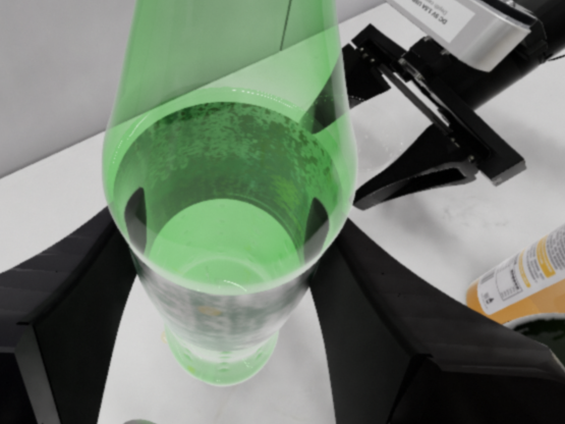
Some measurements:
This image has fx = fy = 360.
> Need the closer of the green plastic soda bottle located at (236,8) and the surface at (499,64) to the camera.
The green plastic soda bottle located at (236,8) is nearer.
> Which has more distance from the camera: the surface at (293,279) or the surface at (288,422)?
The surface at (288,422), by depth.
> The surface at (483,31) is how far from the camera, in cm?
Looks like 16.1 cm.
